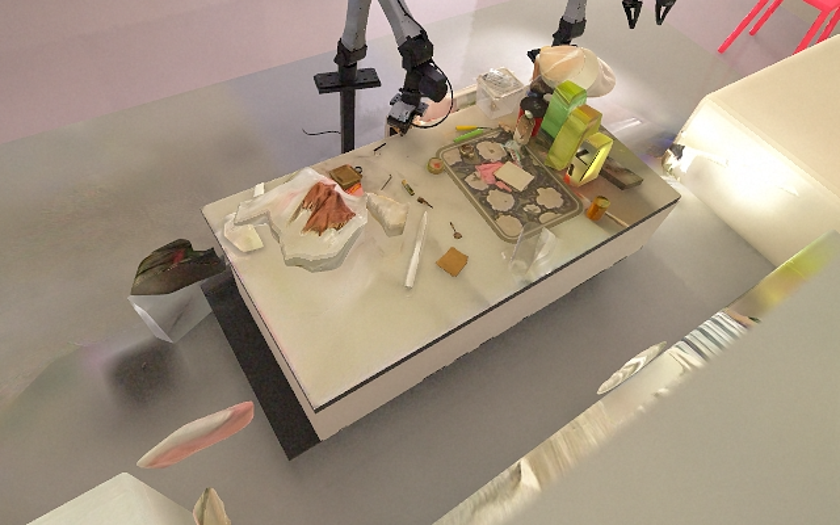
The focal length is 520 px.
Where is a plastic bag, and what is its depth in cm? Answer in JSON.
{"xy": [341, 243], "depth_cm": 126.9}
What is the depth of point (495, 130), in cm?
166.0
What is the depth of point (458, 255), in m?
1.366
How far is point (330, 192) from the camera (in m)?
1.383
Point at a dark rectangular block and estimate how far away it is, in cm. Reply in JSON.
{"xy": [610, 167], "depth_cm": 159.1}
